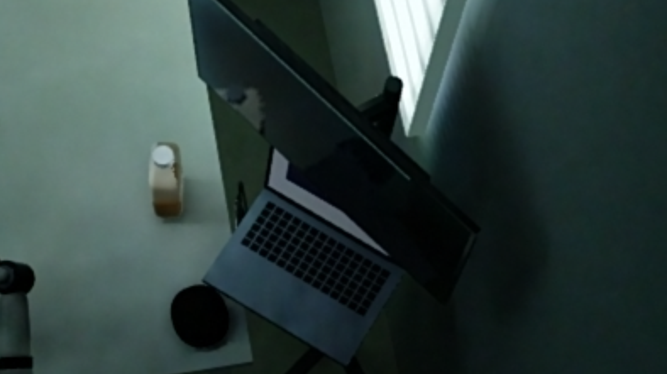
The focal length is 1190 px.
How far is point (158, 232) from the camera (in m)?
2.541
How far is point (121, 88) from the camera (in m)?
2.652
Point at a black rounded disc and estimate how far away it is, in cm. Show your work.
Location: (205, 317)
Endpoints: (199, 284), (199, 346)
Size in pixels = 346 - 284 = 62 px
Real size ≈ 13.3 cm
Distance from the camera = focal length * real size / size in pixels = 1190 * 13.3 / 62 = 255.3 cm
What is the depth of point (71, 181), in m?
2.562
